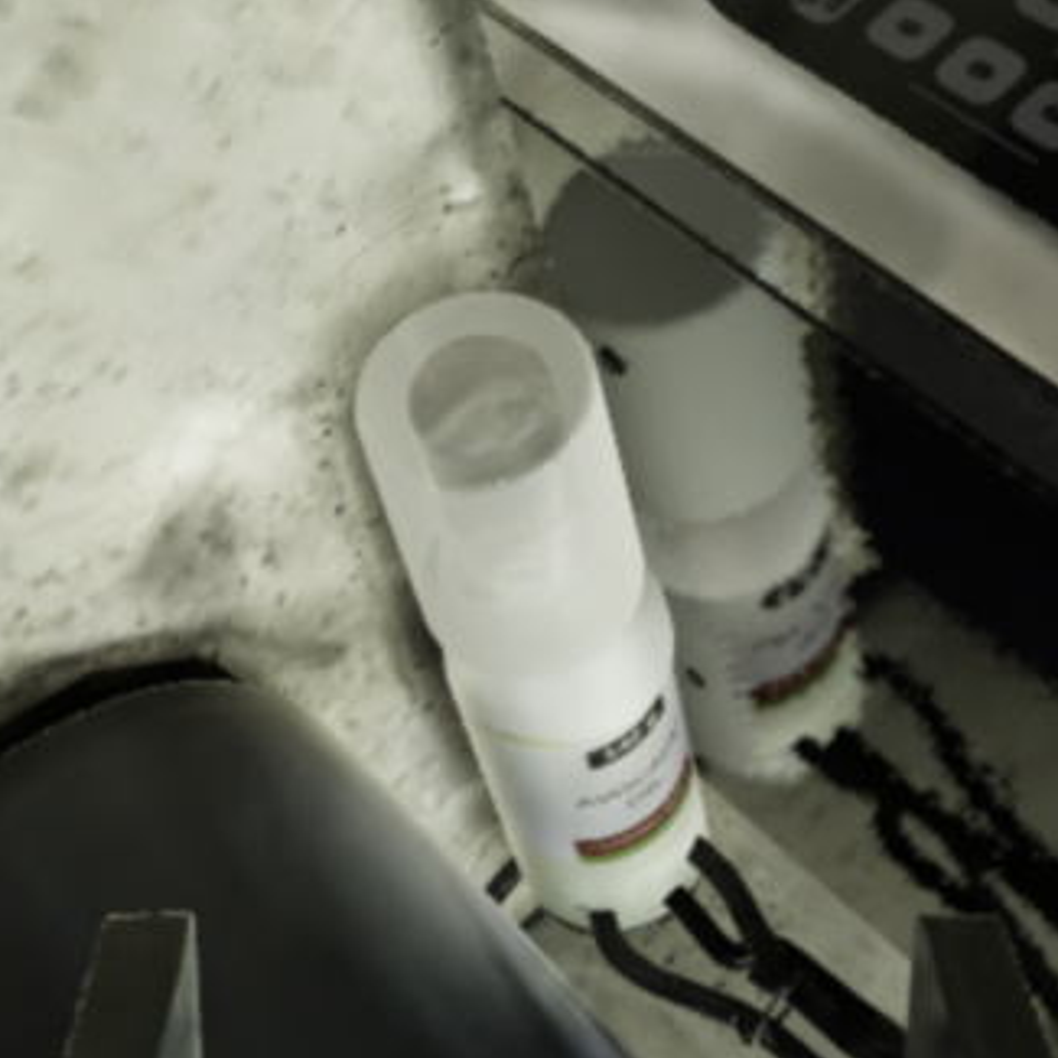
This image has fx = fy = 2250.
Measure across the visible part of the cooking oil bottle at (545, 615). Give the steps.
Physical size ~ 5.3 cm
Opposite edges: (442, 650), (655, 579)
Size in pixels = sqrt((655 - 442)**2 + (650 - 579)**2) = 225 px
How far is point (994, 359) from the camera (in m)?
0.332
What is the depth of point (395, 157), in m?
0.442
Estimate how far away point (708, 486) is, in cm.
46.8
